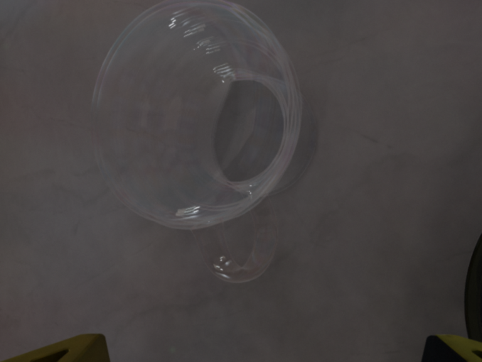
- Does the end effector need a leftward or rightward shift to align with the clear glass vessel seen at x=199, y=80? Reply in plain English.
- Should be left.
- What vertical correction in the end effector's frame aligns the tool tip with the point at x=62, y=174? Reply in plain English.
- It's 2.7 inches down.
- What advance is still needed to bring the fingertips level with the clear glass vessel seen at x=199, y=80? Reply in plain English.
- 3.8 inches from the fingertips.
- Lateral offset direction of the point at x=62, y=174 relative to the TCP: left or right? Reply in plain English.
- Easy: left.
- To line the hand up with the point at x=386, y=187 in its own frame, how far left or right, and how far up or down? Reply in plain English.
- Go 2.8 inches right and 0.7 inches down.
